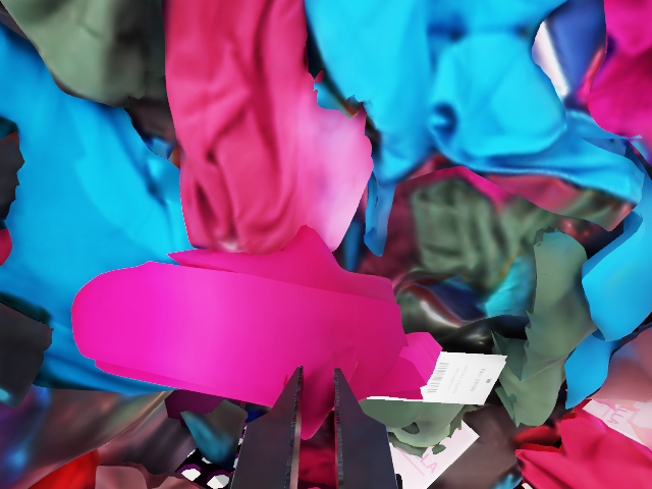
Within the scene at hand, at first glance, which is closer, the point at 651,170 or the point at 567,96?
the point at 567,96

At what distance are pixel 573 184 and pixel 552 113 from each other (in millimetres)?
41

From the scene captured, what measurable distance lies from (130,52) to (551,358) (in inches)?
10.16

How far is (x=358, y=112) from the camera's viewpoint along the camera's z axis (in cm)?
18.5

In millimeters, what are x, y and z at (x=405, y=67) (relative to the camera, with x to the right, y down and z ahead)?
(35, -77, 162)

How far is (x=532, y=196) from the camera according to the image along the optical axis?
0.196 m

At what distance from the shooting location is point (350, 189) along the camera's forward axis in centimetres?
20.1

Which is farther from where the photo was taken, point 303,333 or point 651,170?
point 651,170

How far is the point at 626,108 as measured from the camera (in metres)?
0.165

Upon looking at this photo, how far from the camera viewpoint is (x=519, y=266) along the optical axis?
0.737ft

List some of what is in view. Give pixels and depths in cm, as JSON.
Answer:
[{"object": "magenta garment", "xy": [153, 306], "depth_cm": 17.6}]

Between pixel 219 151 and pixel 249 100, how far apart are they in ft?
0.079

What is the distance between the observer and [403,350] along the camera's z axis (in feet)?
0.504

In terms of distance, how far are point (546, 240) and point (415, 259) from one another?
7.2 cm

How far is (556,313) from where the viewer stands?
0.661 ft

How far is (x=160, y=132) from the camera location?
0.172 metres

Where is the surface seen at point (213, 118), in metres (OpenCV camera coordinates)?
(-0.045, -0.050, 0.149)
